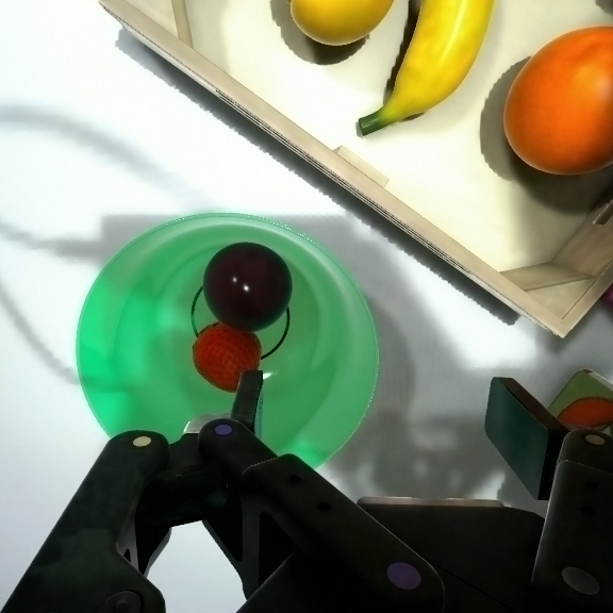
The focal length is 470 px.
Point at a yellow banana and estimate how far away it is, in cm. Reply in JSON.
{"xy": [456, 35], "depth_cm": 23.4}
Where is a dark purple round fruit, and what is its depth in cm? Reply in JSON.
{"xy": [246, 276], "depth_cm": 25.1}
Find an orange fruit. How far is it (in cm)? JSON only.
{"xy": [581, 82], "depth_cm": 21.7}
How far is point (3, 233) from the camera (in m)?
0.300
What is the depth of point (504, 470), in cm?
35.3
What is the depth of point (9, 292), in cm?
31.1
